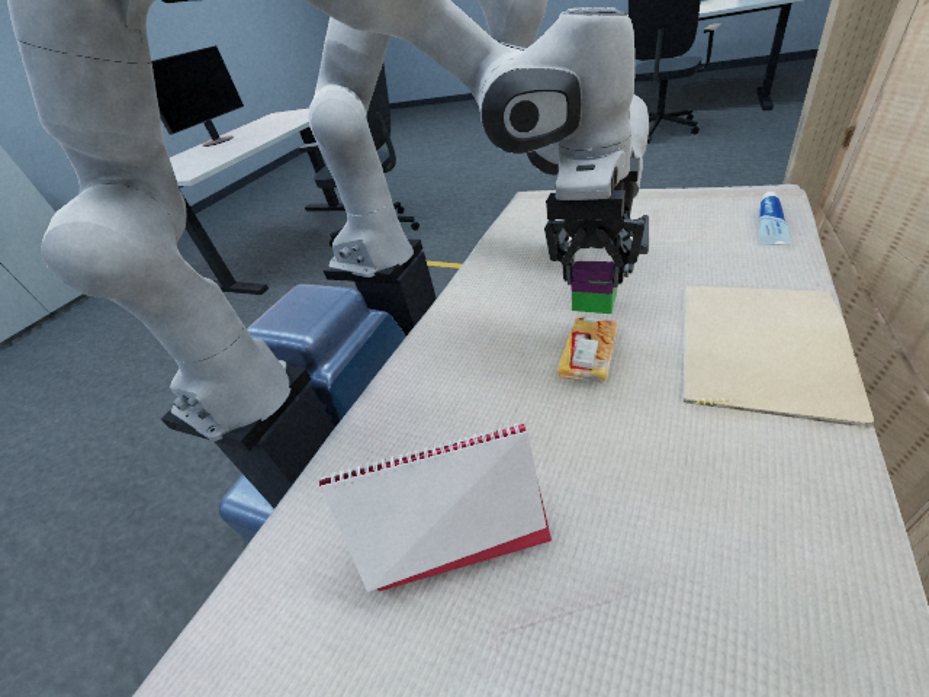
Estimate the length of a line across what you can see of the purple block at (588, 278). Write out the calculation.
Actual size ~ 6.2 cm
Endpoints: (571, 278), (614, 278)
Size in pixels = 614 - 571 = 43 px
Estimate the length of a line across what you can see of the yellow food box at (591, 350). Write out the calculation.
Actual size ~ 7.3 cm
Endpoints: (566, 345), (610, 354)
Size in pixels = sqrt((610 - 566)**2 + (354 - 345)**2) = 45 px
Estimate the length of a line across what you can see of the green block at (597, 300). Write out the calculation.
Actual size ~ 6.6 cm
Endpoints: (571, 300), (615, 300)
Size in pixels = 615 - 571 = 44 px
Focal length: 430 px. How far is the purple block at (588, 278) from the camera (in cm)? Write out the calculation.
Distance = focal length * actual size / size in pixels = 430 * 6.2 / 43 = 62.0 cm
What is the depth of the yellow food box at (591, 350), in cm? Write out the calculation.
Distance = focal length * actual size / size in pixels = 430 * 7.3 / 45 = 69.8 cm
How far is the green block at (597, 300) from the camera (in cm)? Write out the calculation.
Distance = focal length * actual size / size in pixels = 430 * 6.6 / 44 = 64.5 cm
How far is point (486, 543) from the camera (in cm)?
47.7
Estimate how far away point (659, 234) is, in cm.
99.0
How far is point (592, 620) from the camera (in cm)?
43.9
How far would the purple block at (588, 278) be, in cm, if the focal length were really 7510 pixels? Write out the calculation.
Distance = focal length * actual size / size in pixels = 7510 * 6.2 / 43 = 1082.8 cm
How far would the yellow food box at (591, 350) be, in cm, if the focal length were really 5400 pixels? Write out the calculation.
Distance = focal length * actual size / size in pixels = 5400 * 7.3 / 45 = 876.0 cm
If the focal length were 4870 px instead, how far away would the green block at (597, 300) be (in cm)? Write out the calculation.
Distance = focal length * actual size / size in pixels = 4870 * 6.6 / 44 = 730.5 cm
